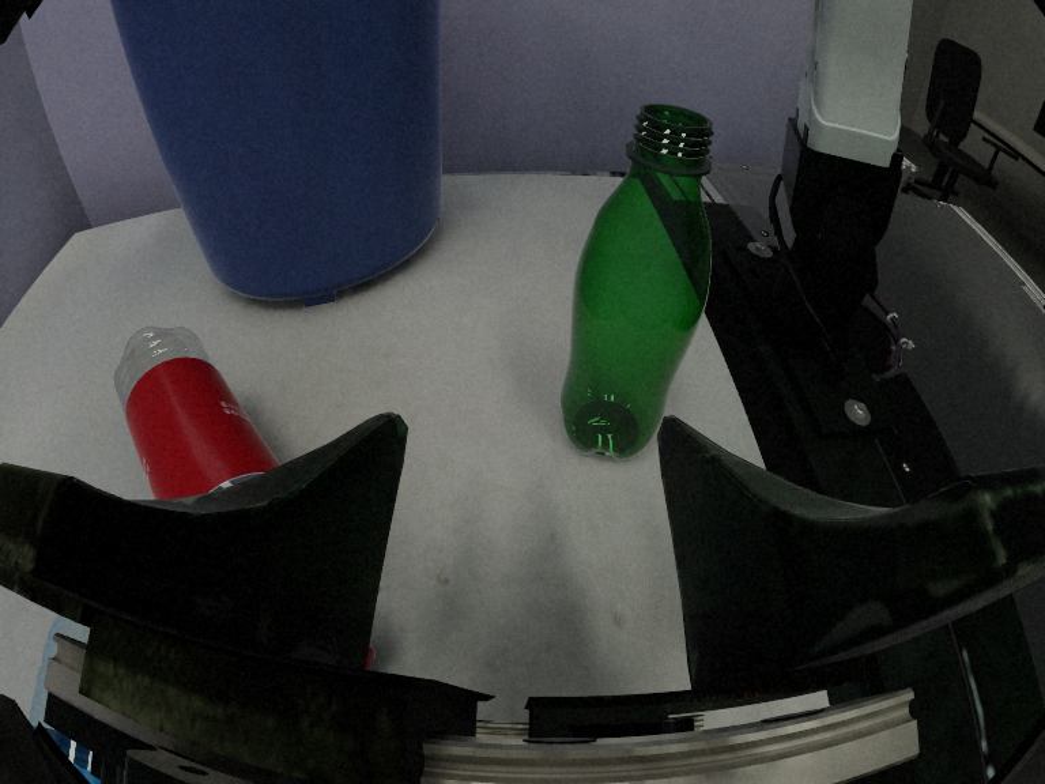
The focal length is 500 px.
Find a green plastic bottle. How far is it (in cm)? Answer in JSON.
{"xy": [634, 353], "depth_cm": 19.1}
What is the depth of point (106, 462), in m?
0.244
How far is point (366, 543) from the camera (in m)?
0.117
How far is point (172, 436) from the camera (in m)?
0.185
